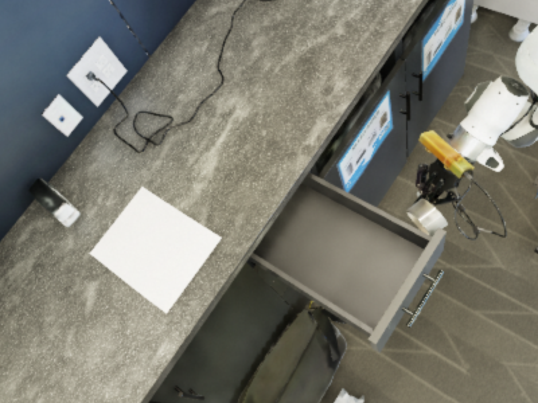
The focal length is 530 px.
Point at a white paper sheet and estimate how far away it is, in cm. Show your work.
Location: (168, 265)
Endpoints: (127, 284), (180, 212)
Size in pixels = √((180 − 127)² + (284 − 212)²) = 89 px
Physical size ≈ 22.0 cm
Distance from the camera = focal length × physical size / size in pixels = 530 × 22.0 / 89 = 131.0 cm
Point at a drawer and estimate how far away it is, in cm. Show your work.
Location: (307, 241)
Endpoints: (320, 306), (385, 212)
Size in pixels = √((385 − 320)² + (306 − 212)²) = 114 px
Physical size ≈ 27.8 cm
Distance from the camera = focal length × physical size / size in pixels = 530 × 27.8 / 114 = 129.2 cm
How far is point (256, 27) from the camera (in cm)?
153.2
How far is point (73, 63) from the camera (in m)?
1.383
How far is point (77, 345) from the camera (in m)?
1.281
